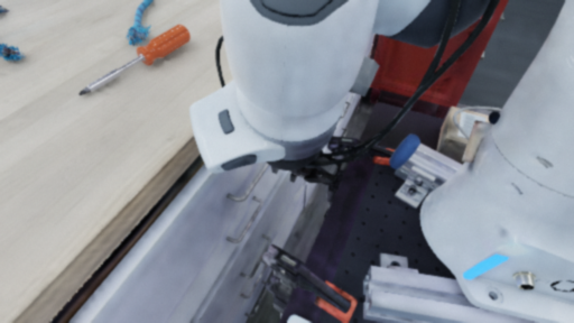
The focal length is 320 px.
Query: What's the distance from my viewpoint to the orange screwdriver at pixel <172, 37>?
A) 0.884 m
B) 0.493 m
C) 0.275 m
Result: B
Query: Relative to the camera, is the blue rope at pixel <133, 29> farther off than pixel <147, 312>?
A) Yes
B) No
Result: A
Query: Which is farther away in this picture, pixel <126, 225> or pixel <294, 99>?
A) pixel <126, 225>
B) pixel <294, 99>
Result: A
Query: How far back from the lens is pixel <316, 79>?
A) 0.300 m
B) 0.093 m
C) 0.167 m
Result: C
